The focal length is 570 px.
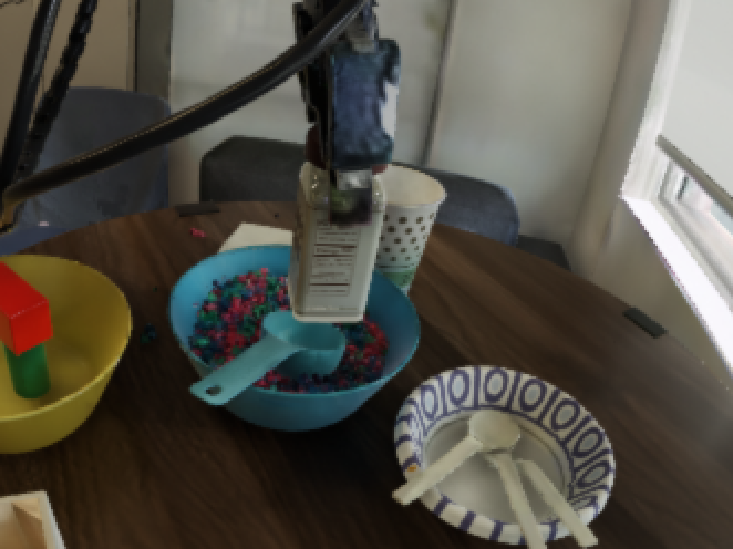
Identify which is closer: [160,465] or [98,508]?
[98,508]

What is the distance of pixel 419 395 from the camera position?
38.1 cm

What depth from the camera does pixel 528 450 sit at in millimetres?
401

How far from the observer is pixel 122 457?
33.4 cm

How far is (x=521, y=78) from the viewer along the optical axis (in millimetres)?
1769

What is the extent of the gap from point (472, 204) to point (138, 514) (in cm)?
136.0

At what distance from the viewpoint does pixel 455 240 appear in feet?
2.220

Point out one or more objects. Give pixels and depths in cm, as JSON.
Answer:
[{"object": "blue bowl", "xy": [277, 415], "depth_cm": 34.8}, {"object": "red block", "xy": [27, 322], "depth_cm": 29.6}, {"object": "blue scoop", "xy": [280, 328], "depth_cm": 41.6}, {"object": "spice jar", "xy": [331, 268], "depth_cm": 31.1}]

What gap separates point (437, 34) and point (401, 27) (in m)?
0.116

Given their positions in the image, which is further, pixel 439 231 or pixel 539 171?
pixel 539 171

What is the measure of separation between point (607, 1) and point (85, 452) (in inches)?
73.86

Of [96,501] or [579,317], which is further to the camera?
[579,317]

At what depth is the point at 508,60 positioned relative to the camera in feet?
5.724

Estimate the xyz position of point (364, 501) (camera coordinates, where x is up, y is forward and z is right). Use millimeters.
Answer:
(-143, 345, 2)

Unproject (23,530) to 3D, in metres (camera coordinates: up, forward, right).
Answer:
(-0.134, 0.233, -0.166)

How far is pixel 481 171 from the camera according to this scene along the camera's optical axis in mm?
1948

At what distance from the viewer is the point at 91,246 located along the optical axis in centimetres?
53.2

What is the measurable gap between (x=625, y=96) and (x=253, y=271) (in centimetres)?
157.2
